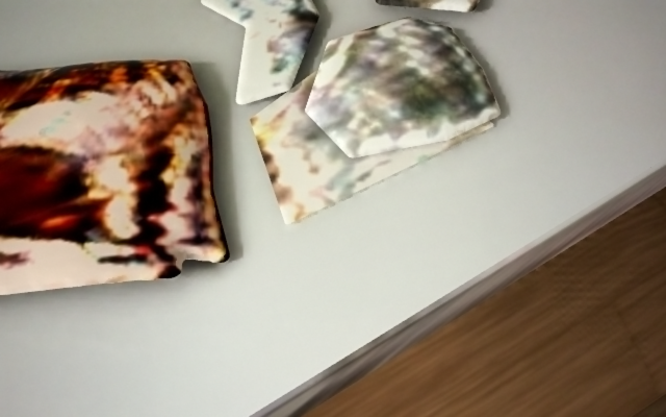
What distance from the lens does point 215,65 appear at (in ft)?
1.33

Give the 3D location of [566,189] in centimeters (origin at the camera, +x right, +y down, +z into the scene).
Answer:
(11.4, -0.9, 34.8)

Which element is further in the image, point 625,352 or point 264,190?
point 625,352

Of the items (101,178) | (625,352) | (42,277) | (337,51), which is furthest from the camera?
(625,352)

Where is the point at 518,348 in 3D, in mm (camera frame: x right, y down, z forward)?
(276, 208, 1058)

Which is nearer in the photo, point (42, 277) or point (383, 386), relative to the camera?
point (42, 277)

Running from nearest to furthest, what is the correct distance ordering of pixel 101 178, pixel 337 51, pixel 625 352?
pixel 101 178 < pixel 337 51 < pixel 625 352

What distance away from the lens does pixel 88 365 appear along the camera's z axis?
0.32 metres

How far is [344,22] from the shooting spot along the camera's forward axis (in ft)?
1.36

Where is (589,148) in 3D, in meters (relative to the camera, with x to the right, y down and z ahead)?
(0.129, -0.030, 0.358)

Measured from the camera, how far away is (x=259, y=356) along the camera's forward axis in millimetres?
318

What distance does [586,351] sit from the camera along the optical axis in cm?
104.8

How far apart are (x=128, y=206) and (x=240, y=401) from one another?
107mm

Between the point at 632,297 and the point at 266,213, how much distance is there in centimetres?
88.8

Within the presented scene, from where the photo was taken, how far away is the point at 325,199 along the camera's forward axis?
353mm

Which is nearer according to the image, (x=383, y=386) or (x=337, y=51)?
(x=337, y=51)

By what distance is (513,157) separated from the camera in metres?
0.36

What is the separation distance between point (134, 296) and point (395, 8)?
0.22m

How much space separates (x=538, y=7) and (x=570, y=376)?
0.76m

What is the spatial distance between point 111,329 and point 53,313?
1.22 inches

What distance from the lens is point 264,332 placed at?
1.061 feet

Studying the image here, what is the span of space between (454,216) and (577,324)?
2.641 ft

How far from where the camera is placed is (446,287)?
1.074ft
